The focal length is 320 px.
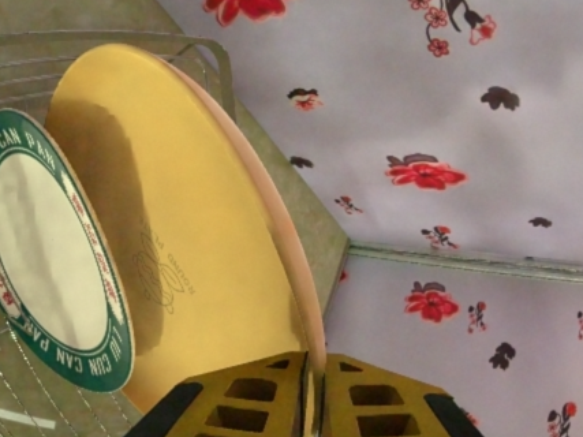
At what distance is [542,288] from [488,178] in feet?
1.10

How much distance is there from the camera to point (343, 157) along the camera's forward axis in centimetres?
45.8

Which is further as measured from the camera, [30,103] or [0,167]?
[30,103]

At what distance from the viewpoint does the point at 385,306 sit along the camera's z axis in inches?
25.79

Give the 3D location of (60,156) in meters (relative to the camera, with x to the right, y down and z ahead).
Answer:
(-0.096, -0.026, 0.107)

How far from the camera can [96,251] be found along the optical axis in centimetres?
13.0

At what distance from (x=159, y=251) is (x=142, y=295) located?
0.04 meters

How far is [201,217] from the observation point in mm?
112

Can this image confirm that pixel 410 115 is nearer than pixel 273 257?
No

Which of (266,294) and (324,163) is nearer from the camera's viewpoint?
(266,294)

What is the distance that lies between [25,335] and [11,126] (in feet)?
0.53

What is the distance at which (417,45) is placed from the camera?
251mm

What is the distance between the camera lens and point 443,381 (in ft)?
1.70

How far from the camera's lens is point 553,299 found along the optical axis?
0.47 meters

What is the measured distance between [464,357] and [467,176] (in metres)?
0.37

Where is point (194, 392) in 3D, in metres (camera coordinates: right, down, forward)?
(-0.020, 0.034, 0.055)

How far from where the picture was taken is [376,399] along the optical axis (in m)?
0.06
